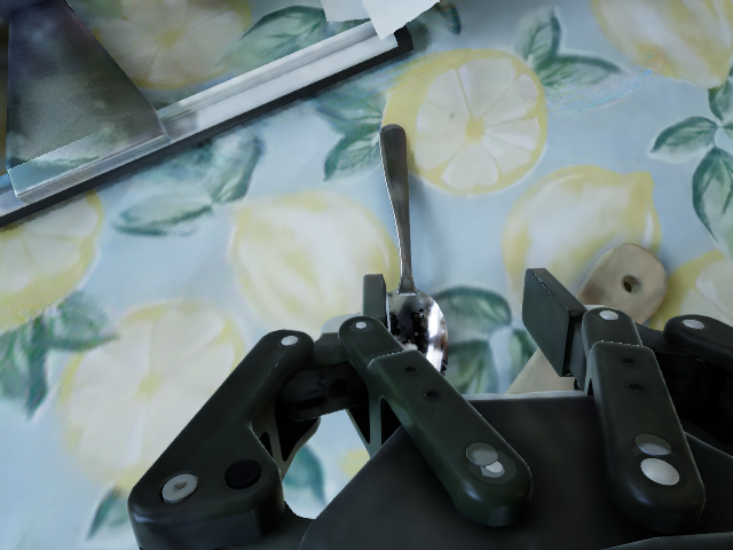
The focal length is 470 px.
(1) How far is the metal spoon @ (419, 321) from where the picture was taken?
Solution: 19.3 centimeters
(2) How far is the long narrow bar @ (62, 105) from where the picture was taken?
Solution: 20.3 centimeters
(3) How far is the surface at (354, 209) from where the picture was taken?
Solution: 20.9 centimeters
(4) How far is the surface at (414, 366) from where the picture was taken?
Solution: 9.6 centimeters
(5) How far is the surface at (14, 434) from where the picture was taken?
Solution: 18.6 centimeters
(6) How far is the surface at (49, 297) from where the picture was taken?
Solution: 19.9 centimeters
